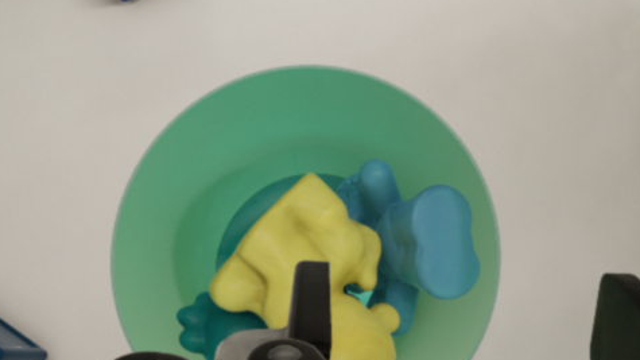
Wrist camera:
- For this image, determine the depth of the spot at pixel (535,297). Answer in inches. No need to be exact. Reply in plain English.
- It's about 15 inches away.
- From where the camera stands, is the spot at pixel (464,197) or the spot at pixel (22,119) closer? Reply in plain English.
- The closer one is the spot at pixel (464,197).
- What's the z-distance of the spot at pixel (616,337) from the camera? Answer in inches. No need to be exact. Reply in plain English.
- 6 inches, roughly.
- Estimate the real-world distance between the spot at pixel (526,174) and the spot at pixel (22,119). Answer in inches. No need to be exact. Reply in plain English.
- Estimated: 10 inches.
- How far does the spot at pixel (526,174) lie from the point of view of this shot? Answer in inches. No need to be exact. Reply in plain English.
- That's 15 inches.
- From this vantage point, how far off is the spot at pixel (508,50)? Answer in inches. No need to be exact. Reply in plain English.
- That's 16 inches.
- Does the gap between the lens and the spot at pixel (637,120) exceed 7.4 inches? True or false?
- True
